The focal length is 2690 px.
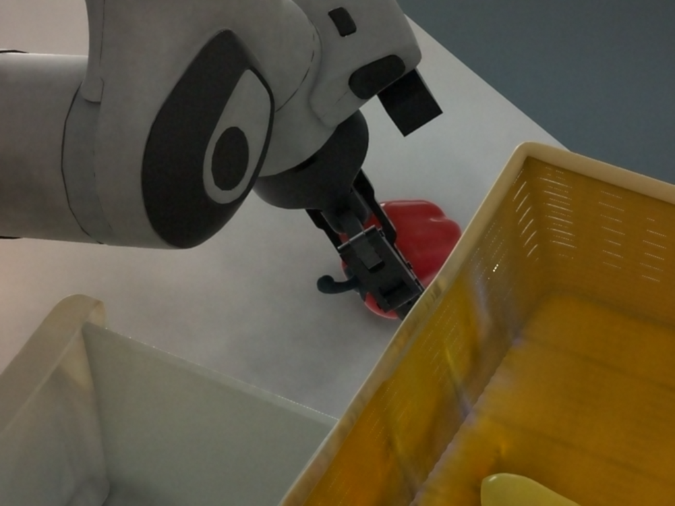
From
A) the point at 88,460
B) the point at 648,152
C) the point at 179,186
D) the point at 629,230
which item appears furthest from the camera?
the point at 648,152

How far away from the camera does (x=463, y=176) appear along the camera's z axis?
1691 mm

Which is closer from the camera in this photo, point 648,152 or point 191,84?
point 191,84

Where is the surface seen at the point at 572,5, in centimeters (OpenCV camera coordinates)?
(24.6, -25.9, 281.9)

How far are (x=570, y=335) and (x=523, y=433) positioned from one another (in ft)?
0.18

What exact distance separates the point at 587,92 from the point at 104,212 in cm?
146.1

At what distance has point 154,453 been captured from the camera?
1502 mm

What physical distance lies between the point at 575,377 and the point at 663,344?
0.04 meters

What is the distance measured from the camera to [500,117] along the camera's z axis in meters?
1.72

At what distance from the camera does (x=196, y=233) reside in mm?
1343

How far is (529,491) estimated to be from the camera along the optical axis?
1091 millimetres

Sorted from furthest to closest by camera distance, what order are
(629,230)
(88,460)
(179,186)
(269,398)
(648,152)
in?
(648,152), (88,460), (269,398), (179,186), (629,230)

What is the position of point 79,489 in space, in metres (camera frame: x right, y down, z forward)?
(-0.148, 0.136, 1.549)

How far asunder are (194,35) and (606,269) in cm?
27.0

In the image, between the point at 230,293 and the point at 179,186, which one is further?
the point at 230,293

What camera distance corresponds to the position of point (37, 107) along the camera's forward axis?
1.34 meters

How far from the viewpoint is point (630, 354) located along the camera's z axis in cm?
117.0

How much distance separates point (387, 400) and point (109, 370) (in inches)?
15.05

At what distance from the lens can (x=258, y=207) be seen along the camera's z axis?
5.557 ft

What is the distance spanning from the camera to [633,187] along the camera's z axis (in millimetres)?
1152

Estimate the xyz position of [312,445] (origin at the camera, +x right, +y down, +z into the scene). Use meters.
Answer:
(-0.013, 0.101, 1.412)

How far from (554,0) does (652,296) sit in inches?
66.10
